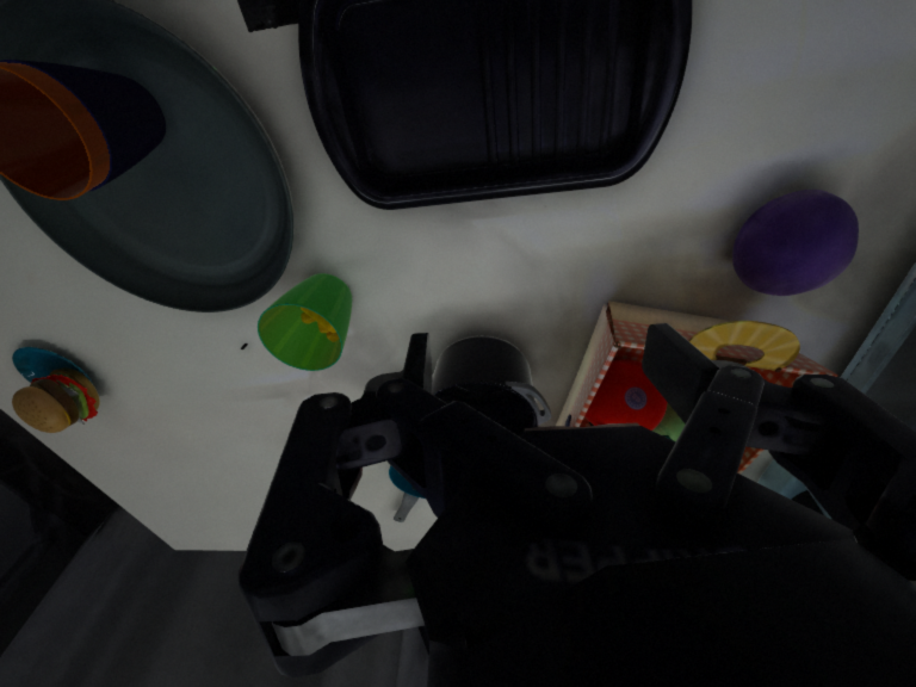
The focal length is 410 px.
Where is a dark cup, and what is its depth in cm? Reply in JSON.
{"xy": [111, 97], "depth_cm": 27.8}
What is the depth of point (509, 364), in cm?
41.2
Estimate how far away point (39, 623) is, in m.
1.311
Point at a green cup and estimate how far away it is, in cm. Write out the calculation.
Pixel: (336, 301)
Opposite edges: (277, 358), (348, 288)
Apparent size = sqrt((348 - 277)^2 + (358 - 288)^2) = 100 px
Physical size ≈ 9.6 cm
Depth = focal length * physical size / apparent size = 410 * 9.6 / 100 = 39.4 cm
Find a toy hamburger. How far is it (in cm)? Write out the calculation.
Pixel: (42, 408)
Opposite edges: (45, 376), (66, 427)
Apparent size = sqrt((66 - 45)^2 + (427 - 376)^2) = 55 px
Physical size ≈ 6.8 cm
Depth = focal length * physical size / apparent size = 410 * 6.8 / 55 = 50.7 cm
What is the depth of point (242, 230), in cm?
39.1
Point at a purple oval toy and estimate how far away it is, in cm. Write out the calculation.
Pixel: (774, 261)
Opposite edges: (780, 197), (811, 290)
Apparent size = sqrt((811 - 780)^2 + (290 - 197)^2) = 98 px
Physical size ≈ 7.7 cm
Depth = focal length * physical size / apparent size = 410 * 7.7 / 98 = 32.2 cm
